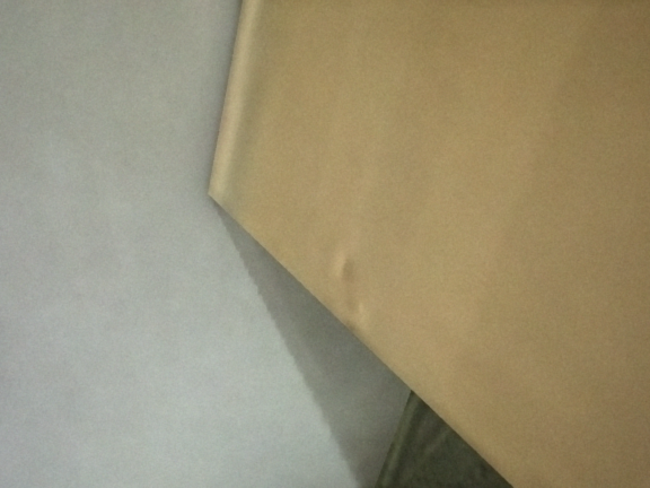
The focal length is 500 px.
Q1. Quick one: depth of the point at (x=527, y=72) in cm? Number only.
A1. 16.4

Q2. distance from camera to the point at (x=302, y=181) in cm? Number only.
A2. 27.3

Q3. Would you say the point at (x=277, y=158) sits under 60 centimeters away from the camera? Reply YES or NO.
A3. YES.

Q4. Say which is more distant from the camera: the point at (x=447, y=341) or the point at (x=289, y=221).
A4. point at (x=289, y=221)

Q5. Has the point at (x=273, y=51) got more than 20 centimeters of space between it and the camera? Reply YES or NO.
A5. YES.

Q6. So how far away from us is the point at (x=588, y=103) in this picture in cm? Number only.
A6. 14.8

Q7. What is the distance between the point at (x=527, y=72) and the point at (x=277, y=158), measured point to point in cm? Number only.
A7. 16.3

